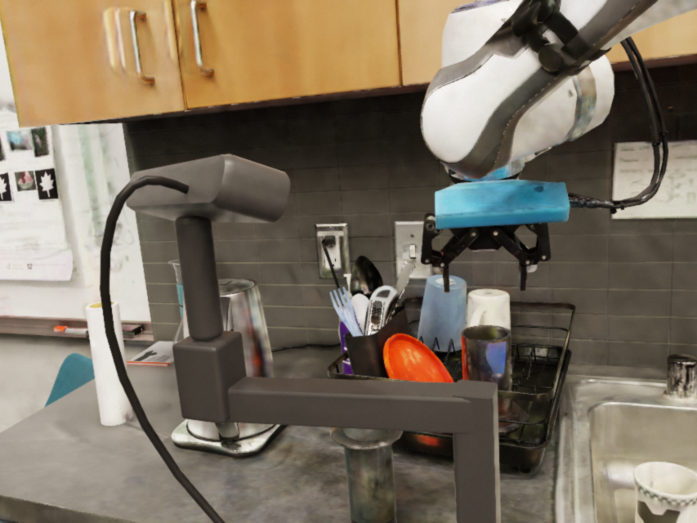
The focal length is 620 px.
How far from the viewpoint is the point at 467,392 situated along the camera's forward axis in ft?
1.262

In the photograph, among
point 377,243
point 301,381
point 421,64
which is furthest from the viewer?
point 377,243

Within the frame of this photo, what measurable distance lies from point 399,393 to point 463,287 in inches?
28.73

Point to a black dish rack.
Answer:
(508, 395)

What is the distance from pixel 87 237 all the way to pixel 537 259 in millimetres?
1283

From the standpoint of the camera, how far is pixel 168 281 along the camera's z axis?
1398mm

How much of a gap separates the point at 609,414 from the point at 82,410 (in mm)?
892

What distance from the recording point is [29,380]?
6.091ft

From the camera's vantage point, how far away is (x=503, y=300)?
3.533ft

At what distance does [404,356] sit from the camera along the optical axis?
0.933 meters

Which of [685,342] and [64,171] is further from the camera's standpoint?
[64,171]

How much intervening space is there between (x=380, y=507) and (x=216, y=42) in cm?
68.2

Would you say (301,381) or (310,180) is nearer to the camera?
(301,381)

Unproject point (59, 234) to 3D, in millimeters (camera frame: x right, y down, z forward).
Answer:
(-777, -71, 1632)

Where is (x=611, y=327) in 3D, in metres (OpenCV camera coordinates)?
(0.465, 0.116, 1.120)

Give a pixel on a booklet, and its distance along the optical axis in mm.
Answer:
(160,358), 1319 mm

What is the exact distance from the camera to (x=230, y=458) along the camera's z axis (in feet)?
2.941

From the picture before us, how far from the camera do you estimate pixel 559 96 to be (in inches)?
21.06

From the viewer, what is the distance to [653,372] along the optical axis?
109.6cm
